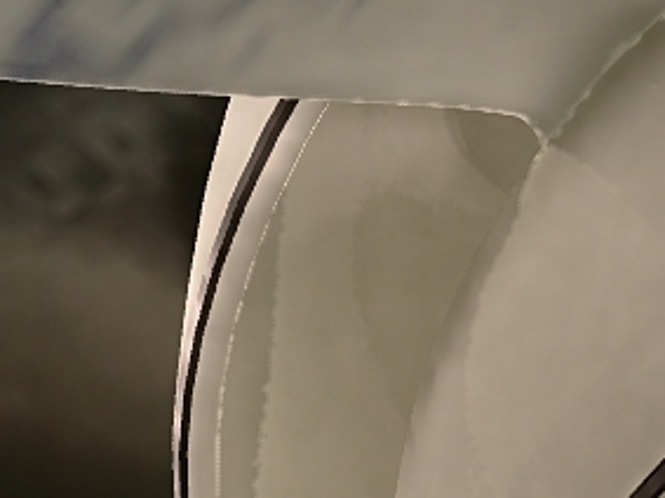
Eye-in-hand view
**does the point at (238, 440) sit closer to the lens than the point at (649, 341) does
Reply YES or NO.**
NO

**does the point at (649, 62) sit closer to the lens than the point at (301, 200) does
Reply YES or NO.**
YES

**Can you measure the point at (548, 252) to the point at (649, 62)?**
I get 1.4cm.

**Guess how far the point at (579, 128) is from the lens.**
Close to 8.3cm.

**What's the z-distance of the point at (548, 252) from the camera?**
7.6cm, roughly.

